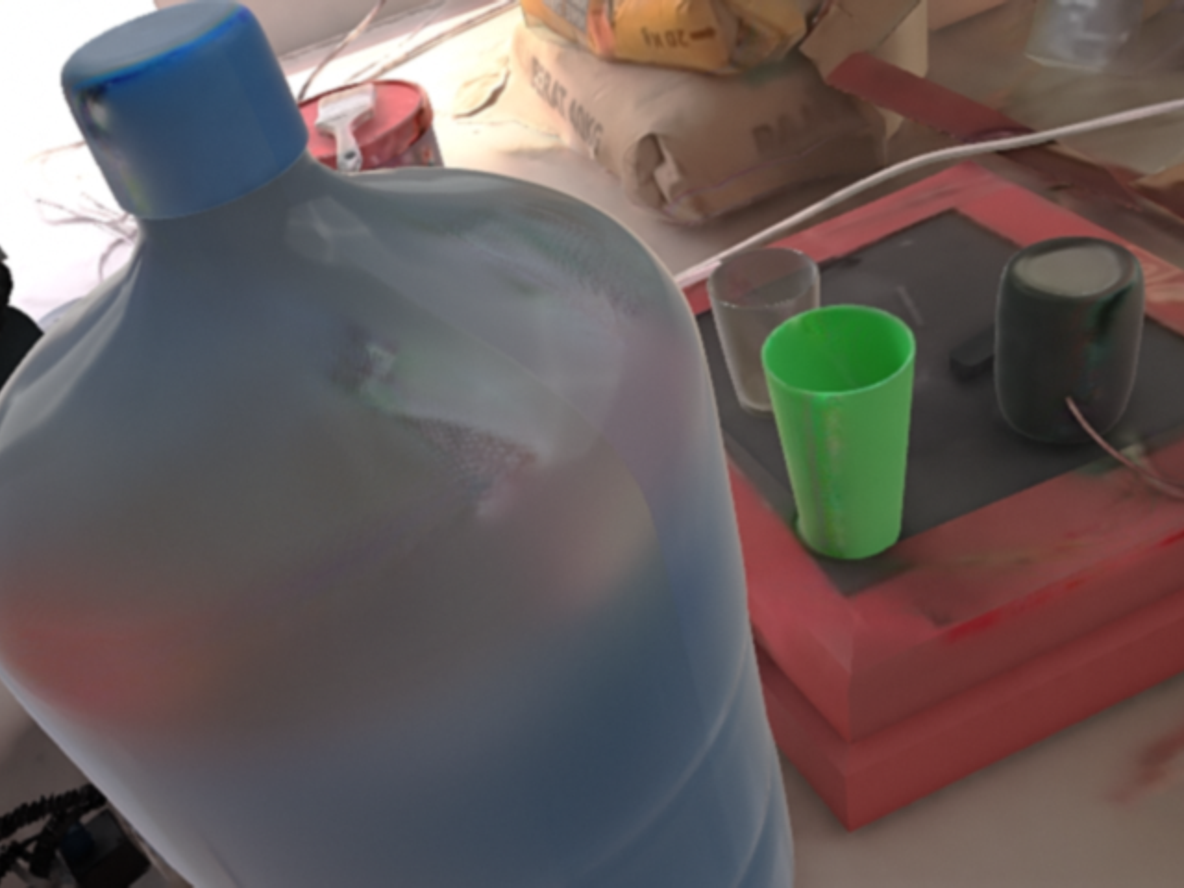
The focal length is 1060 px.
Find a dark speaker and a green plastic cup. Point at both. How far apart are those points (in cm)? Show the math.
Dark speaker: pixel (1059, 308), depth ≈ 55.7 cm
Green plastic cup: pixel (868, 383), depth ≈ 57.4 cm
Offset across the image ≈ 10.3 cm
Depth offset = 57.4 - 55.7 = 1.7 cm
Distance = √(offset across the image² + depth offset²) = √(10.3² + 1.7²) = 10.4 cm
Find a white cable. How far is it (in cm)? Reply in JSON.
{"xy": [689, 278], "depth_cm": 80.9}
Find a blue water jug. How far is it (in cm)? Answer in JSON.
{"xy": [526, 587], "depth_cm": 27.8}
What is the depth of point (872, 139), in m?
1.095
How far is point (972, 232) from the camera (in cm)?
80.3
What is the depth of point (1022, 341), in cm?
58.2
